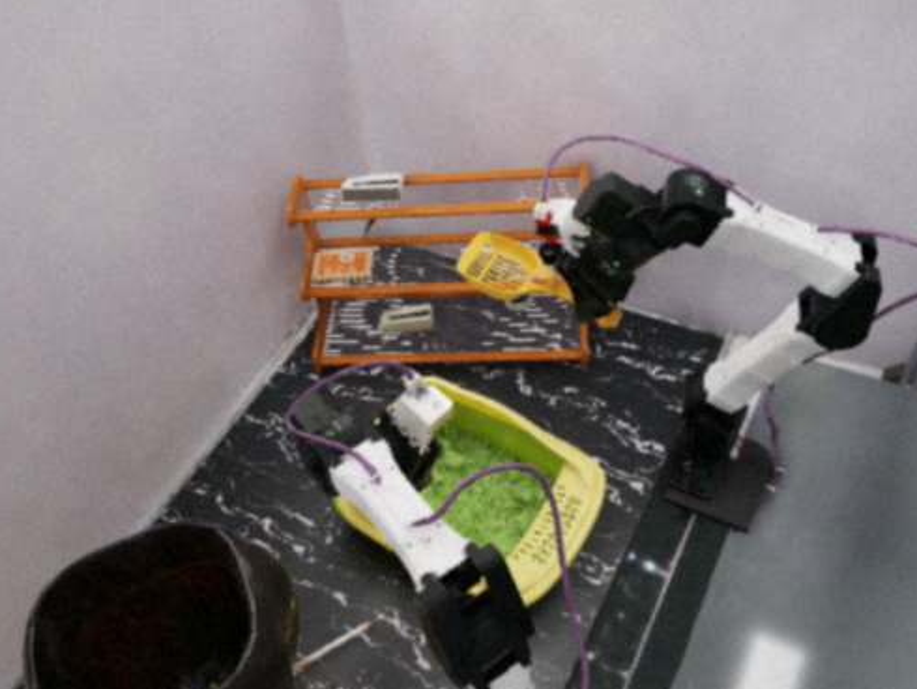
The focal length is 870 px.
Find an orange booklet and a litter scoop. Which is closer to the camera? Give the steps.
Orange booklet: pixel (345, 263), depth ≈ 154.3 cm
Litter scoop: pixel (506, 246), depth ≈ 130.2 cm
Compare the depths: 130.2 < 154.3
Answer: litter scoop
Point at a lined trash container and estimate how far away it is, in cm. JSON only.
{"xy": [180, 603], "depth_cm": 115.5}
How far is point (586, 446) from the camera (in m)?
1.424
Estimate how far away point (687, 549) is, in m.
1.284
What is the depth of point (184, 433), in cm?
147.1
